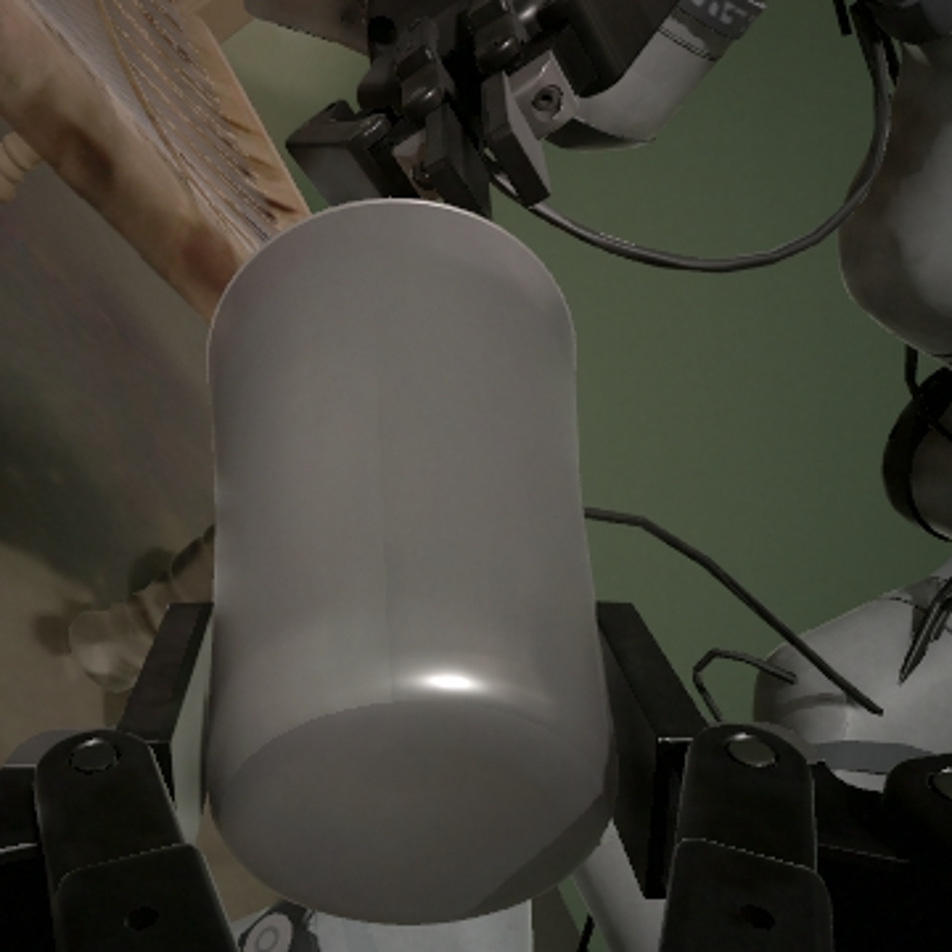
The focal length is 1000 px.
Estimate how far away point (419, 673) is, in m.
0.11
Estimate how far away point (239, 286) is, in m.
0.19
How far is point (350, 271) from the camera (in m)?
0.17
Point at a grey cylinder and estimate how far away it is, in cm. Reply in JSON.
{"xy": [371, 710], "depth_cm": 11.2}
